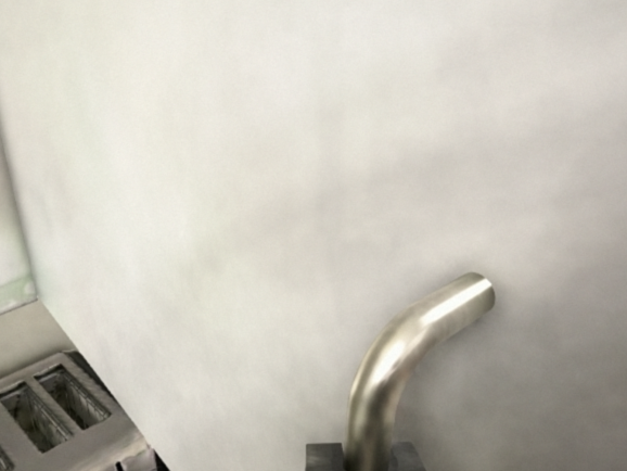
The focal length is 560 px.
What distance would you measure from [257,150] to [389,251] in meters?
0.047

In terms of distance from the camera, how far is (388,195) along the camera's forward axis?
0.358 ft

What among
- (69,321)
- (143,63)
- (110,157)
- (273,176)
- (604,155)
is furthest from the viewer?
(69,321)

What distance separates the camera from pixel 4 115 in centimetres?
33.5

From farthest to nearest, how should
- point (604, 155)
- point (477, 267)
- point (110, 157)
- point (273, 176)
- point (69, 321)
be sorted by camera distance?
point (69, 321) → point (110, 157) → point (273, 176) → point (477, 267) → point (604, 155)

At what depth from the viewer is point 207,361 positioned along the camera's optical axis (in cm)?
20.2

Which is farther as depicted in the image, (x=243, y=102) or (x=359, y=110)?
(x=243, y=102)

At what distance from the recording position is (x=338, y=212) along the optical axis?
12.2 centimetres

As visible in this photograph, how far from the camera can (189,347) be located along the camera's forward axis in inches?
8.34

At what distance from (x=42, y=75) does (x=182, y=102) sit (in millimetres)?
132

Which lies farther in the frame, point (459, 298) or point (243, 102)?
point (243, 102)

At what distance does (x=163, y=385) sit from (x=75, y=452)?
45.5 cm

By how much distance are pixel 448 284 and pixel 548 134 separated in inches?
1.15

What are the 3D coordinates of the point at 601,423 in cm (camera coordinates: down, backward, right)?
(3.0, -8.8, 4.5)

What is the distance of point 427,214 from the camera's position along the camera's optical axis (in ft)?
0.337

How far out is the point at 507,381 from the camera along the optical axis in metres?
0.100

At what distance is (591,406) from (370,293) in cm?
4.8

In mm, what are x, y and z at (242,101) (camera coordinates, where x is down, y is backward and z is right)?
(-33, -139, -18)

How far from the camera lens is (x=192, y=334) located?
0.675 ft

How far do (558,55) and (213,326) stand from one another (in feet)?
0.469

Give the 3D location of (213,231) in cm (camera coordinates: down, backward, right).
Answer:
(-0.1, -17.0, -3.1)

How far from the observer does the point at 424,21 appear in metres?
0.092

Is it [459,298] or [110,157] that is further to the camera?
[110,157]
